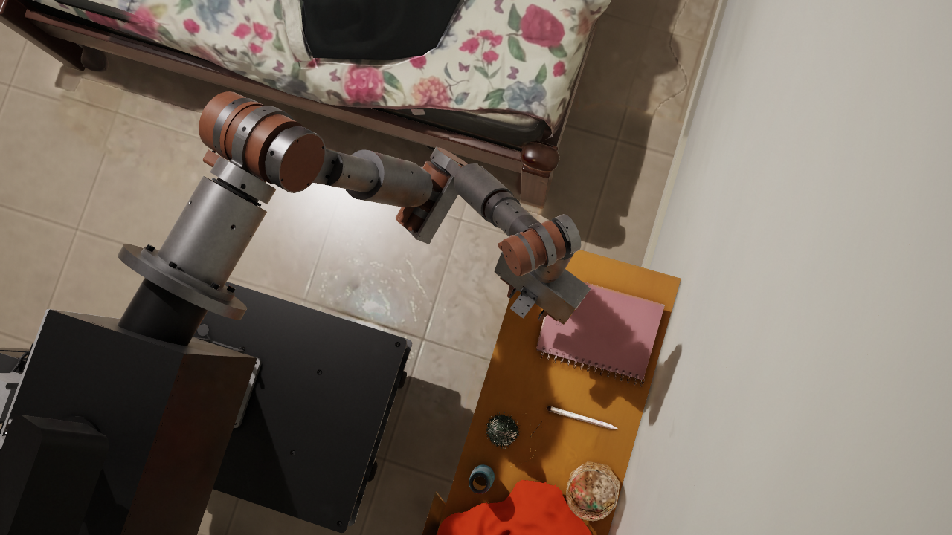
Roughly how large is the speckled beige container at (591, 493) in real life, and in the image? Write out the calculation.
True span ≈ 8.7 cm
Edges: (566, 486), (617, 496)
Span in pixels = √((617 − 566)² + (496 − 486)²) = 52 px
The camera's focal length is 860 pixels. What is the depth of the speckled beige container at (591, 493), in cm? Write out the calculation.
Distance from the camera = focal length × true span / span in pixels = 860 × 8.7 / 52 = 143.9 cm
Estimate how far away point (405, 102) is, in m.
2.01
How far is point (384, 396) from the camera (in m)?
2.01
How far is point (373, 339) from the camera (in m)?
2.02
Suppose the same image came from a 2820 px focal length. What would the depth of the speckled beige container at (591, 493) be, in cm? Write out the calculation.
Distance from the camera = focal length × true span / span in pixels = 2820 × 8.7 / 52 = 471.8 cm
